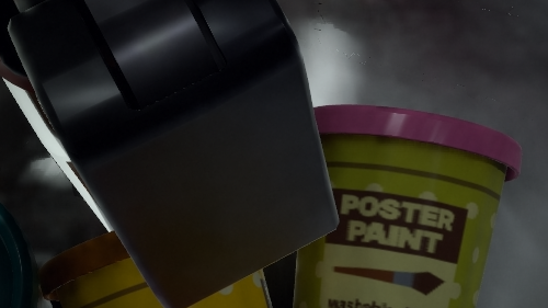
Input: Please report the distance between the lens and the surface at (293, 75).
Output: 156 mm
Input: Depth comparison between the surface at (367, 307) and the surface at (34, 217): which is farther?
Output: The surface at (34, 217)
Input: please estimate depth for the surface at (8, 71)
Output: 254 mm
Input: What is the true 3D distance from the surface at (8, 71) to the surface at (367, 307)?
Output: 92 mm
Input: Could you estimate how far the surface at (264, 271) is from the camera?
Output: 344 mm
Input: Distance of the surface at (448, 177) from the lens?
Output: 303 mm
